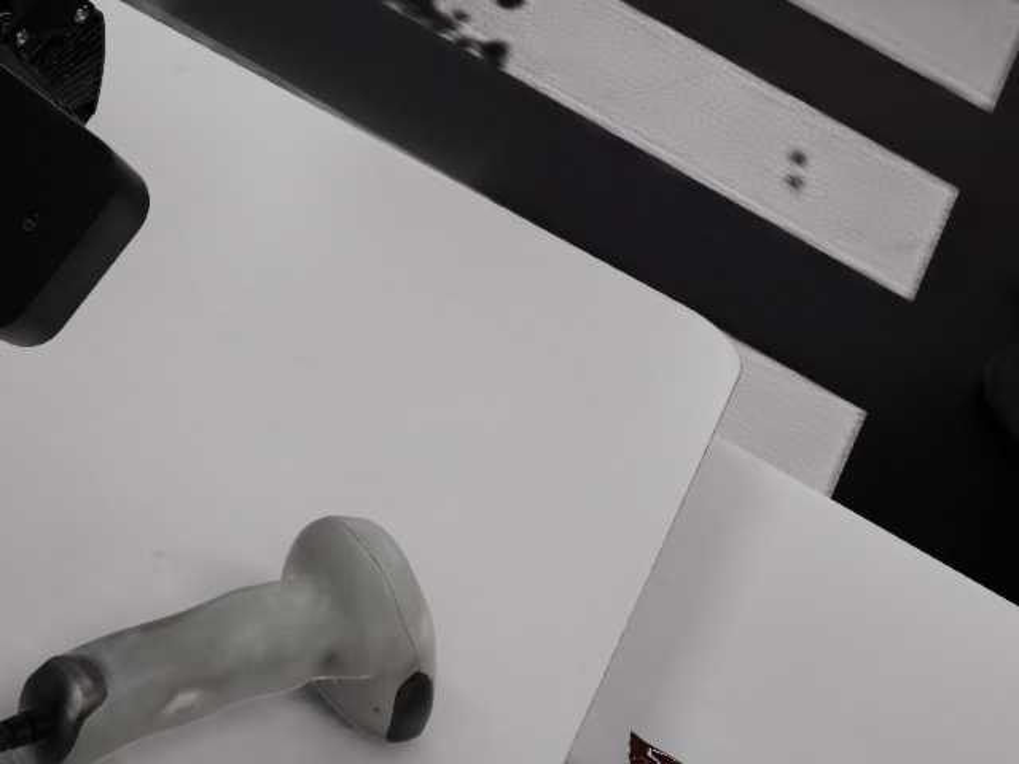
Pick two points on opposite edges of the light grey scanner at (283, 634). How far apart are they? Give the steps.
True span ≈ 13.0 cm
Edges: (70, 649), (434, 624)
Span in pixels = sqrt((434 - 70)^2 + (649 - 624)^2) = 365 px
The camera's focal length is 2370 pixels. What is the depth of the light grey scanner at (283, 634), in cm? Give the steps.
Distance = focal length * true span / span in pixels = 2370 * 13.0 / 365 = 84.4 cm
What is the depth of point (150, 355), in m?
1.008
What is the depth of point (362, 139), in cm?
123.0
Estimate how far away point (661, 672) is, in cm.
105.1
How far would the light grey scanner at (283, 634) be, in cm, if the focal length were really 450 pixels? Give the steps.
Distance = focal length * true span / span in pixels = 450 * 13.0 / 365 = 16.0 cm
